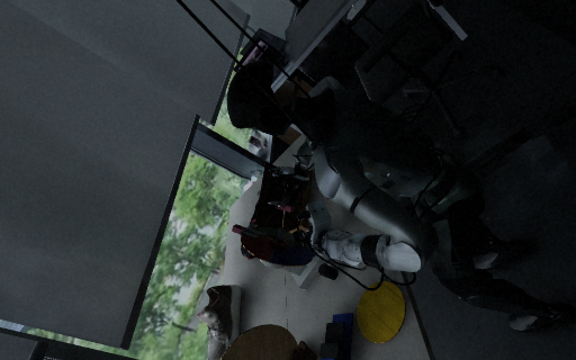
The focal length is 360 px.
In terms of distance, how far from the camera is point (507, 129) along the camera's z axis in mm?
1642

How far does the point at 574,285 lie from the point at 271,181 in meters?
1.064

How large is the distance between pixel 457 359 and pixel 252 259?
33.98 inches

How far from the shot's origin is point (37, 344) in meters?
1.063

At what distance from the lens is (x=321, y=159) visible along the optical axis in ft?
2.257

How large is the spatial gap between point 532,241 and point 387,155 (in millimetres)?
986

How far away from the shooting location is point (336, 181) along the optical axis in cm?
65.5

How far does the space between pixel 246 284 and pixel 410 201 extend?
0.911m

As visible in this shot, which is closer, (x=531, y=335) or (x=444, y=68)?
(x=531, y=335)

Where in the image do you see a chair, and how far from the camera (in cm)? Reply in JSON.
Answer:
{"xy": [386, 62], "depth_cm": 183.1}

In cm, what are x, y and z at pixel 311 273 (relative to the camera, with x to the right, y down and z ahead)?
(6.5, 26.4, 100.5)

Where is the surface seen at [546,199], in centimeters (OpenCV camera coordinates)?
(98.8, 7.5, 137.1)

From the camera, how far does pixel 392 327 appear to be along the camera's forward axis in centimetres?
74.3

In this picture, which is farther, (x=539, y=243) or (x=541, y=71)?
(x=541, y=71)

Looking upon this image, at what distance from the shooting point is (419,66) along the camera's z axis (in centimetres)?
165.4

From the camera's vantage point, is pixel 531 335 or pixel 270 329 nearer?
pixel 270 329

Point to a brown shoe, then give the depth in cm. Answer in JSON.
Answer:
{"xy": [230, 327], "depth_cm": 118.3}

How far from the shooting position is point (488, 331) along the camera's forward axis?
1.316m

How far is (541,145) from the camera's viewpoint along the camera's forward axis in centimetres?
148.3
